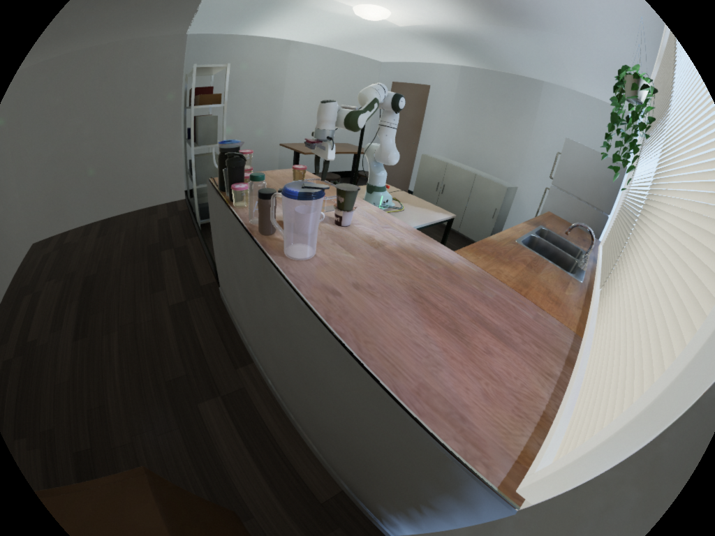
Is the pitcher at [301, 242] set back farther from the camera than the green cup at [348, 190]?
No
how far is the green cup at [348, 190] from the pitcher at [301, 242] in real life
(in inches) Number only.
11.9
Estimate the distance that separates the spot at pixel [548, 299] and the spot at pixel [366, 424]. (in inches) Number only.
31.3
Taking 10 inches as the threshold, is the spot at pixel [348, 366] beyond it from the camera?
Yes
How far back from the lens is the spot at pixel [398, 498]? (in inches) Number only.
22.7
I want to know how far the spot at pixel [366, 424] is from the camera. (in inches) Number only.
22.7
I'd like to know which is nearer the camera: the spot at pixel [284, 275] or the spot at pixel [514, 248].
spot at pixel [284, 275]
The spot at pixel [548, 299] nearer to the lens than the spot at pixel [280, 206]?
Yes
